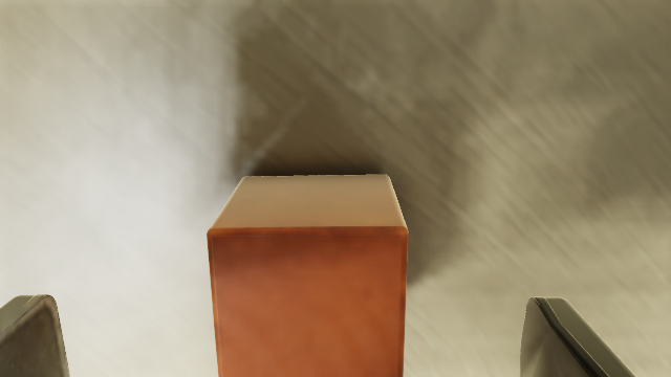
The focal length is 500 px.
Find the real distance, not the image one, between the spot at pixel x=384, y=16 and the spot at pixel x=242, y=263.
6.8 centimeters
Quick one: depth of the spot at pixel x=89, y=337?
14.9 centimeters
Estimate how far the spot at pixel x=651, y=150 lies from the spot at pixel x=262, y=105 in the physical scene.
10.1 centimeters
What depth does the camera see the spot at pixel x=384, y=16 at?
12.2 centimeters
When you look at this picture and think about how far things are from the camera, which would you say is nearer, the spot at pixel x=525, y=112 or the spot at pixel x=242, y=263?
The spot at pixel x=242, y=263
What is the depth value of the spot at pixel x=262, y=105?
12.8 centimeters
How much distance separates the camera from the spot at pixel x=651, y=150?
13.1 centimeters
